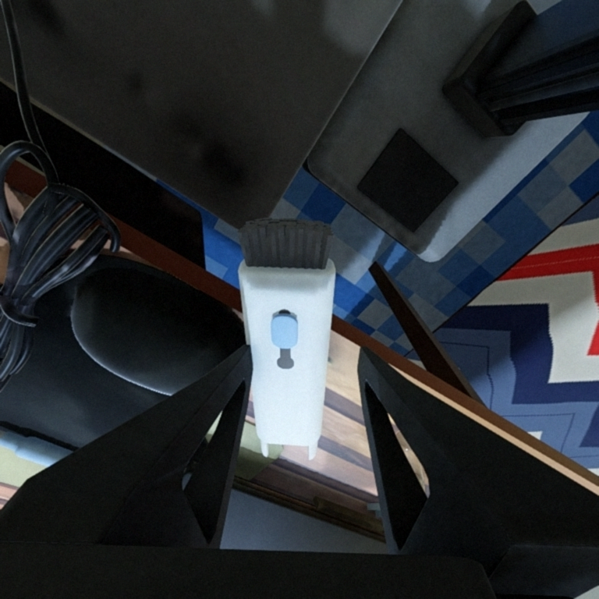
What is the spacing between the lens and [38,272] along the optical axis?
100 millimetres

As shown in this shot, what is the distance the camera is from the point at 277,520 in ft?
0.604

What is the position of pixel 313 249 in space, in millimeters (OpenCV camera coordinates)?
(5, -18, 91)

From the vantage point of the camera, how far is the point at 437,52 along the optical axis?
1.647 feet

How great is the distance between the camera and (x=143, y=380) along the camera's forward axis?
0.124 m

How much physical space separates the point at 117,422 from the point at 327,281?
0.578 ft

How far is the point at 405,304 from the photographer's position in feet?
2.122

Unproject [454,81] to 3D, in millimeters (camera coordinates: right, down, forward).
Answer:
(295, -415, 482)

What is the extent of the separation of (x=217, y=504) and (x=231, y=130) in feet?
0.952

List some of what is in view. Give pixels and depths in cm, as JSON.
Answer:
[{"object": "white cleaning brush", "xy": [276, 336], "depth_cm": 10.2}, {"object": "bundled black cord", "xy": [12, 315], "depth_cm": 9.5}]

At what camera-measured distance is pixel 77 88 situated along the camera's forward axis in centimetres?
23.5

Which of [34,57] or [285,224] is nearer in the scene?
[285,224]

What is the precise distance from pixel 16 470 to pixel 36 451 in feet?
0.225

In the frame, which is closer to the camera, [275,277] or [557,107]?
[275,277]

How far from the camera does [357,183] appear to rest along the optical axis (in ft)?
2.036

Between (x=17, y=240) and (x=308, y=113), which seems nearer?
(x=17, y=240)

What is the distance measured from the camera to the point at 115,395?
15.6 cm

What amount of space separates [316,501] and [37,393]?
21.0 centimetres
